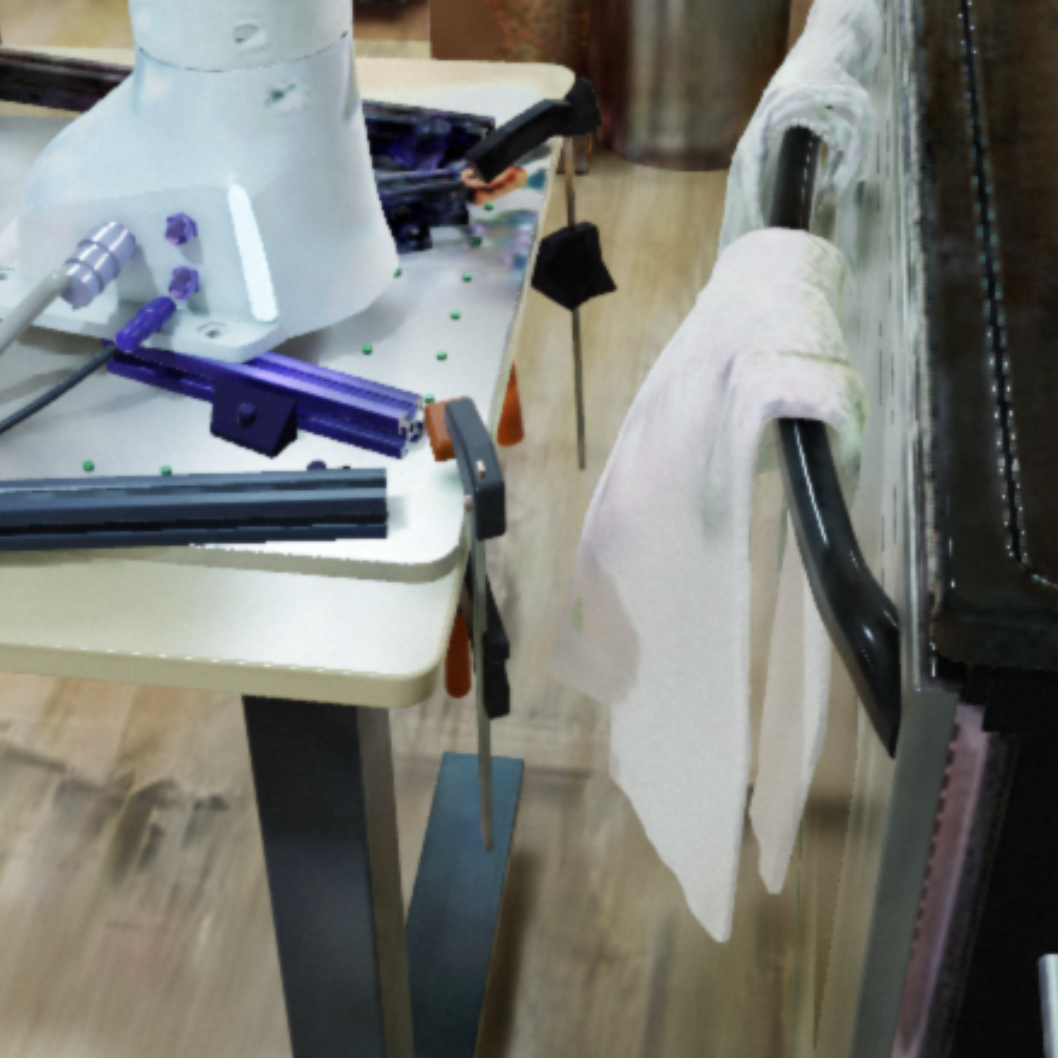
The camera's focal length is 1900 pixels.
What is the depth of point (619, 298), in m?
2.479
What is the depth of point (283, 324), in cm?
98.1
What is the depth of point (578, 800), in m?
1.818
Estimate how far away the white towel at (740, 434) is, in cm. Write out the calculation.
Real span ~ 32.6 cm
Opposite edges: (634, 806), (799, 229)
Span in pixels = sqrt((799 - 634)**2 + (806 - 229)**2) = 600 px
Depth = focal length * real span / span in pixels = 1900 * 32.6 / 600 = 103.2 cm
